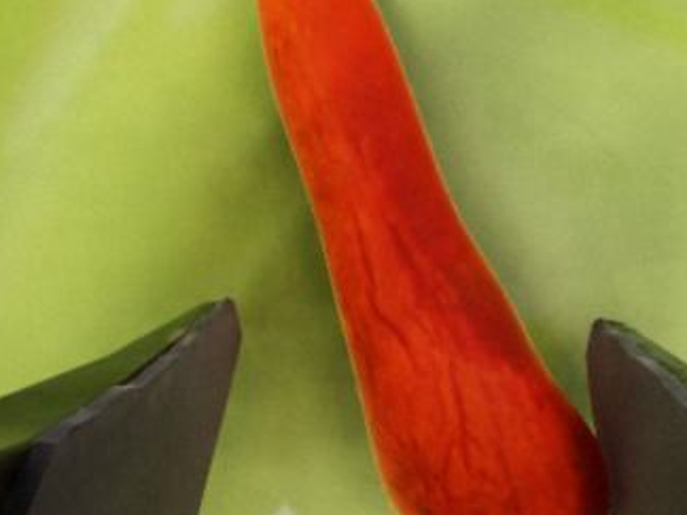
**Question:** Of the red orange carrot at (x=431, y=331) and pixel (x=13, y=107), which sits deeper in the scene?
**Answer:** pixel (x=13, y=107)

**Question:** Pixel (x=425, y=431) and pixel (x=683, y=378): which is further from the camera?
**Answer:** pixel (x=425, y=431)

**Question:** Camera-to-pixel (x=247, y=477) range?
**Answer:** 16.5 cm

